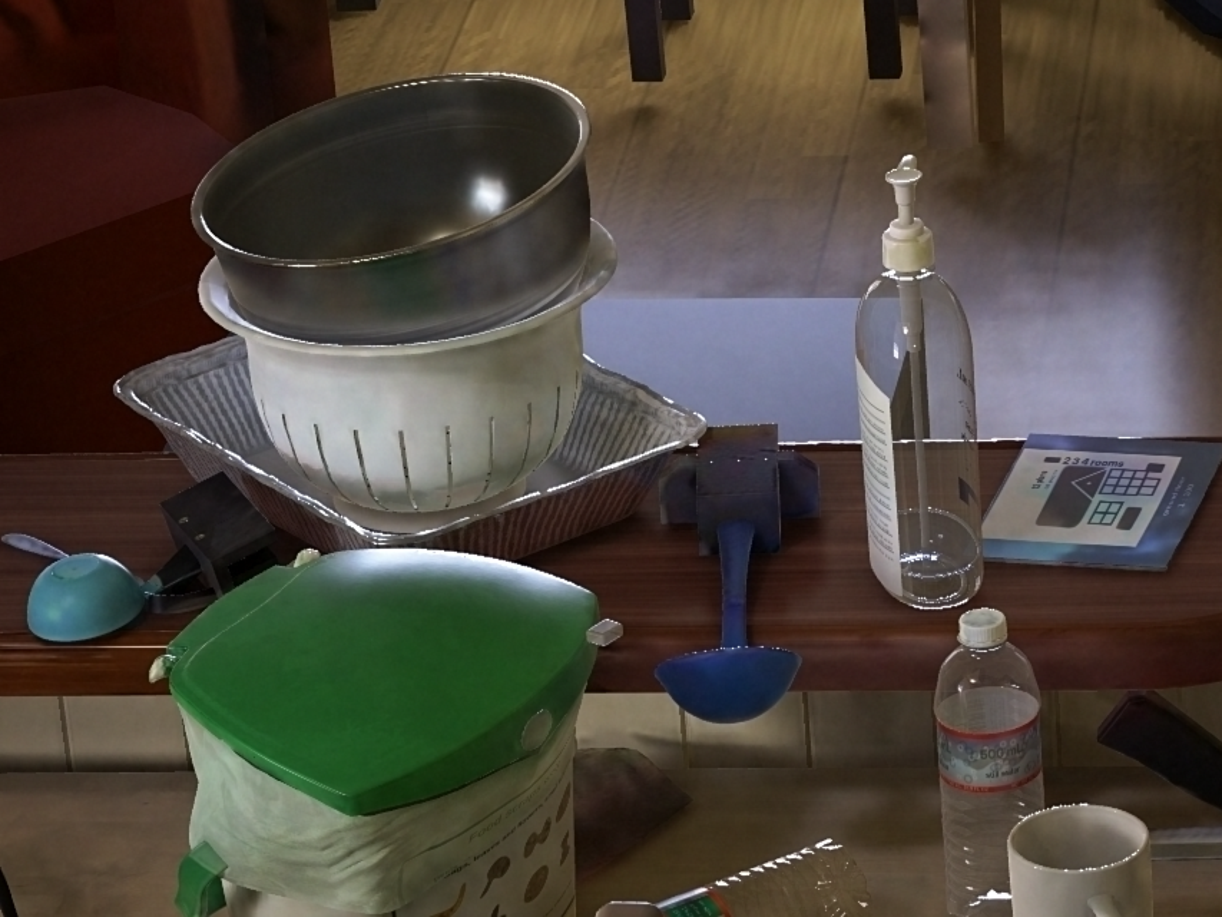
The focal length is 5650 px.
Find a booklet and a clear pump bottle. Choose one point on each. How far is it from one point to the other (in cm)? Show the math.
Booklet: pixel (1037, 513), depth ≈ 354.5 cm
Clear pump bottle: pixel (926, 366), depth ≈ 336.4 cm
Gap in the image plane ≈ 11.8 cm
Depth gap = 354.5 − 336.4 = 18.1 cm
Distance = √(gap in the image plane² + depth gap²) = √(11.8² + 18.1²) = 21.6 cm
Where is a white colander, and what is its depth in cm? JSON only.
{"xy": [437, 453], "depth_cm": 351.6}
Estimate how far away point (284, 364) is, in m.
3.518
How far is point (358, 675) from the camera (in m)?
3.243
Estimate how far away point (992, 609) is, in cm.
334.4
